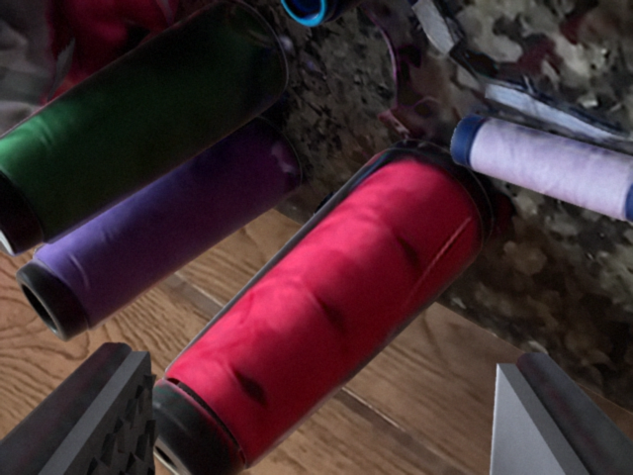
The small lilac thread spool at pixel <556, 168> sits 197 mm from the camera.
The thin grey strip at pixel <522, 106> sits 206 mm from the camera.
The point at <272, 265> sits 229 mm from the camera.
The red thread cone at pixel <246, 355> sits 206 mm from the camera.
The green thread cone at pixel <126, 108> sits 242 mm from the camera.
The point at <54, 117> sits 237 mm from the camera.
